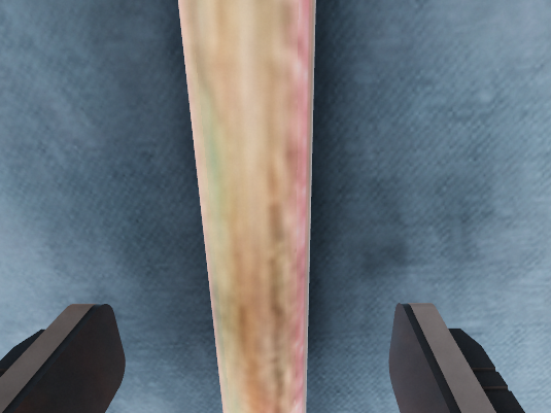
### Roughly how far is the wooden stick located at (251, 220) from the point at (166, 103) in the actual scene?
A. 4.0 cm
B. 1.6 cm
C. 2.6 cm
A.

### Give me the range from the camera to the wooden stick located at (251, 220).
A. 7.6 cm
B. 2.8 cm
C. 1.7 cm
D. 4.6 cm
A.

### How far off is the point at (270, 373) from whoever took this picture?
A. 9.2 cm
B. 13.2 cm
A.

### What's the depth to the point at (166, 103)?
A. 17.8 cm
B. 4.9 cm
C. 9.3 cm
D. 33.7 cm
C.

